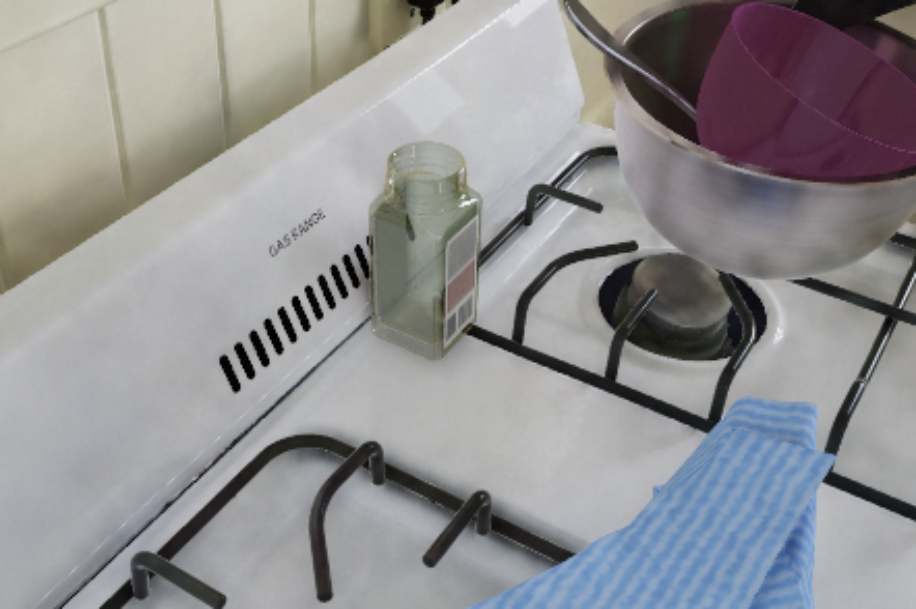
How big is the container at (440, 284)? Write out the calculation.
Real size ≈ 11.5 cm
Edges: (419, 355), (428, 141)
Apparent size = √((428 − 419)² + (355 − 141)²) = 214 px
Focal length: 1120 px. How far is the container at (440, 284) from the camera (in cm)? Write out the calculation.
Distance from the camera = focal length × real size / apparent size = 1120 × 11.5 / 214 = 60.2 cm
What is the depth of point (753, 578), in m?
0.377
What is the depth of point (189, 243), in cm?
51.7
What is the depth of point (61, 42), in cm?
52.7
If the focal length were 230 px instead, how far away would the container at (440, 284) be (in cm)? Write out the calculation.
Distance from the camera = focal length × real size / apparent size = 230 × 11.5 / 214 = 12.4 cm
